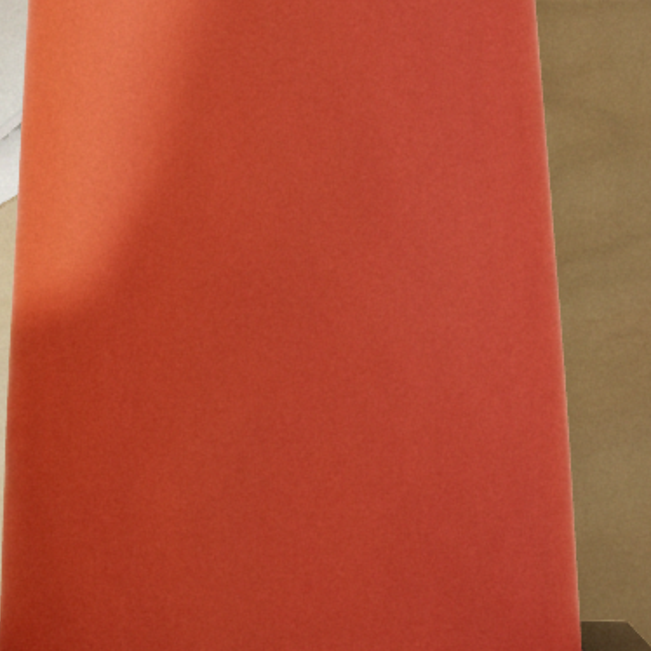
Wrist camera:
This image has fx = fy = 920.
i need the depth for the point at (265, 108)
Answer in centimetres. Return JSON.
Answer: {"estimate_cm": 6}
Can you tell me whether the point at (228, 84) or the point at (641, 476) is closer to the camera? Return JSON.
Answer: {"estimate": "point at (228, 84)"}
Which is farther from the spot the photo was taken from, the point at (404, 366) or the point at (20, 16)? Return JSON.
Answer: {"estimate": "point at (20, 16)"}
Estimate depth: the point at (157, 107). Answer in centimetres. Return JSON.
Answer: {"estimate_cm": 6}
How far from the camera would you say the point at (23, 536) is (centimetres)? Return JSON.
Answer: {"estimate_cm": 6}
